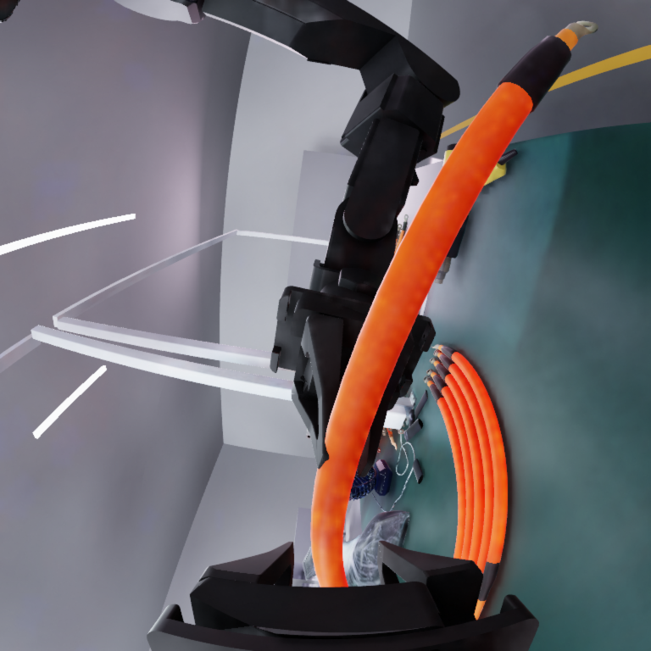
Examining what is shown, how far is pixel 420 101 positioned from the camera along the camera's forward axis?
0.962ft

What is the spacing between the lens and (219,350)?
2.839 feet

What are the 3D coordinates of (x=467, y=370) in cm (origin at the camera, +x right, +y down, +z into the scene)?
(22.1, 6.9, 46.8)

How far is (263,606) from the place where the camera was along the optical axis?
65mm

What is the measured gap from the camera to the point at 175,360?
0.757 meters

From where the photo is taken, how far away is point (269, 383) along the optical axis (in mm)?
745

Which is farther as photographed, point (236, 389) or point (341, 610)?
point (236, 389)

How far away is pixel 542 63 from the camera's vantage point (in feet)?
0.300

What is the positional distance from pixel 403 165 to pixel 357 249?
10.1 cm

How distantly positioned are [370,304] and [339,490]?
115 mm

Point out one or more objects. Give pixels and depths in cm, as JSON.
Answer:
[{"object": "white beams", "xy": [138, 360], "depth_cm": 73.1}, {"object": "orange cable", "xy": [330, 520], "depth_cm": 14.3}]

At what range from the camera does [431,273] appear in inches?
4.60

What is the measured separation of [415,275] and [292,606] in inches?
4.60

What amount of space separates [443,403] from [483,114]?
0.516 m

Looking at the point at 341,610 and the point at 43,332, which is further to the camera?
the point at 43,332

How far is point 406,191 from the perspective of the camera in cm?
28.1

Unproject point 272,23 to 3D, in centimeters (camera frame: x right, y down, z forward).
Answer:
(-6.0, -34.1, 25.0)

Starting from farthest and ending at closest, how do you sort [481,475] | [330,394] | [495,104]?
[481,475], [330,394], [495,104]
